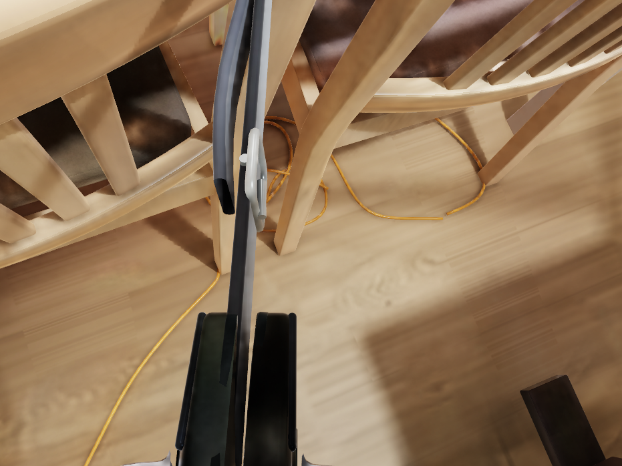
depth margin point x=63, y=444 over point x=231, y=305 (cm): 83.3
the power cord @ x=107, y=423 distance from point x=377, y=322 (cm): 49.8
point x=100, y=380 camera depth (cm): 96.7
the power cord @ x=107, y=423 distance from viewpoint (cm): 94.8
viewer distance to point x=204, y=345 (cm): 9.4
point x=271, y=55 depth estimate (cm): 33.9
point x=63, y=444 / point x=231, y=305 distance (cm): 97.7
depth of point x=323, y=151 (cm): 68.0
